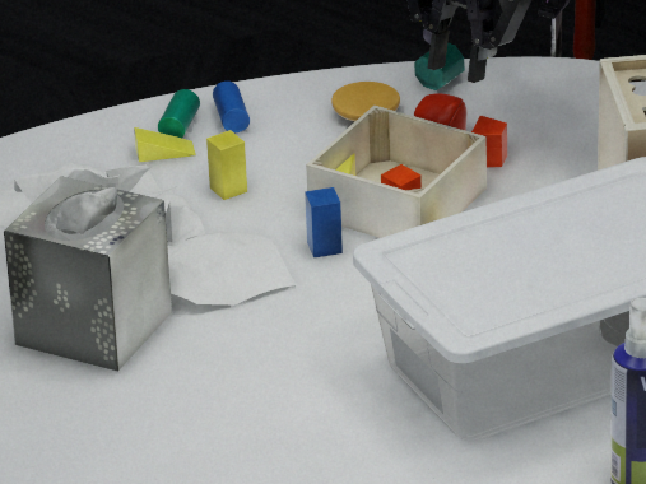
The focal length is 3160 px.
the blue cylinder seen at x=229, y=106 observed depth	3.30 m
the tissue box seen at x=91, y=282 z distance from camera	2.90 m
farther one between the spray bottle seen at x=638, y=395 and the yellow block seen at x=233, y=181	the yellow block
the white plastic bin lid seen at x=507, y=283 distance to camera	2.84 m
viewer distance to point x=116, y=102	4.76 m
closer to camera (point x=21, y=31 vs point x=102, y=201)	point x=102, y=201
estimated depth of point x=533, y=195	2.96 m
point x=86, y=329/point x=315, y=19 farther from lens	point x=315, y=19
